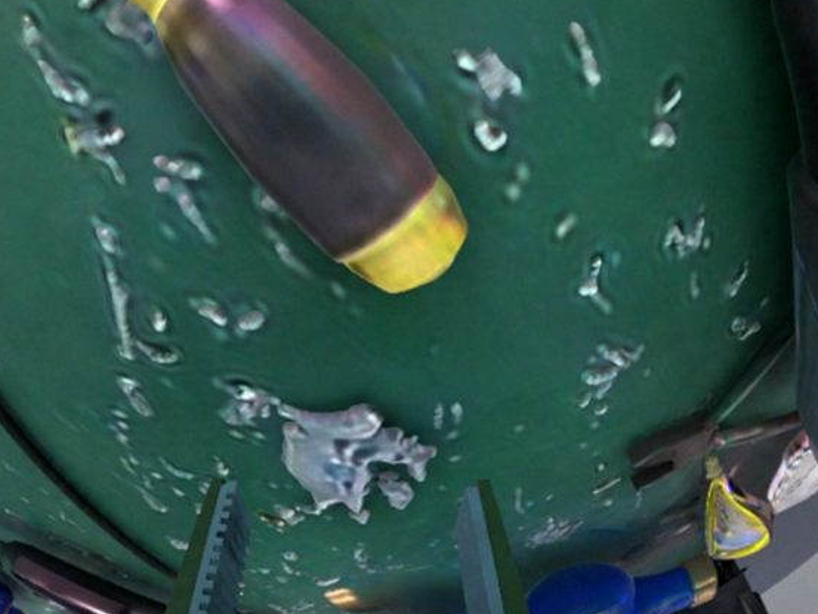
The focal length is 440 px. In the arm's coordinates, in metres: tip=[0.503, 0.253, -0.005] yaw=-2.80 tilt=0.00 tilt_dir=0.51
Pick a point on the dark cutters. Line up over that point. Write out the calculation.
Dark cutters: at (682, 441)
Where the gripper would land: (351, 458)
Error right in the picture ≈ 0.127 m
Error up in the picture ≈ -0.008 m (as if seen from straight overhead; perspective puts the point's pixel above the landing spot)
Picture right, in the arm's axes = (cos(yaw), sin(yaw)) = (cos(-2.80), sin(-2.80)) = (-0.942, -0.335)
Picture up, in the arm's axes = (-sin(yaw), cos(yaw)) = (0.335, -0.942)
Move = error right × picture right + error up × picture up = 0.127 × (-0.942, -0.335) + (-0.008) × (0.335, -0.942) = (-0.122, -0.035) m
New position = tip + move = (0.503, 0.253) + (-0.122, -0.035) = (0.381, 0.218) m
Distance to move = √((-0.122)² + (-0.035)²) = 0.127 m
Already lined up (within 0.02 m)? 0.127 ≥ 0.02, so no
